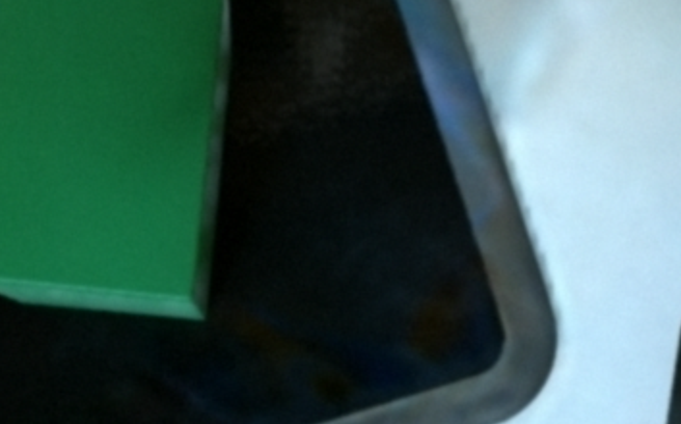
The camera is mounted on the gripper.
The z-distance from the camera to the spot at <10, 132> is 14 centimeters.
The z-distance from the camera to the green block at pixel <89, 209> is 14 centimeters.
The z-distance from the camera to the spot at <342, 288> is 18 centimeters.
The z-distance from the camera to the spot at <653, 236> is 19 centimeters.
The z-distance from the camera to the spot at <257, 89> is 18 centimeters.
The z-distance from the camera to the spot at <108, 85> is 14 centimeters.
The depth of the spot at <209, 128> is 14 centimeters.
